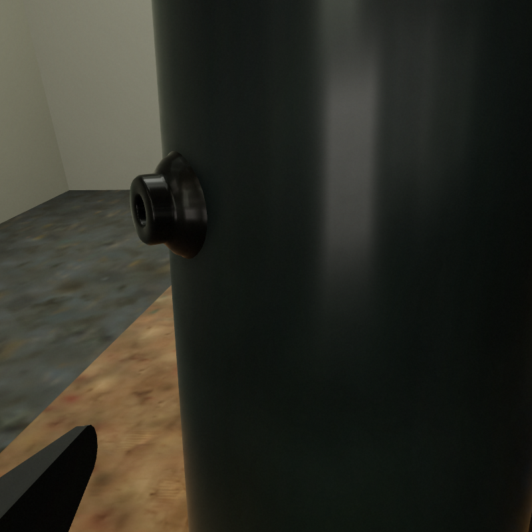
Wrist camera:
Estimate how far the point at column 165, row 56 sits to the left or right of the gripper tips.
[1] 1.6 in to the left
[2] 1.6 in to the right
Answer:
1
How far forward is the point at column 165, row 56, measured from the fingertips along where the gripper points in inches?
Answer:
0.4 in
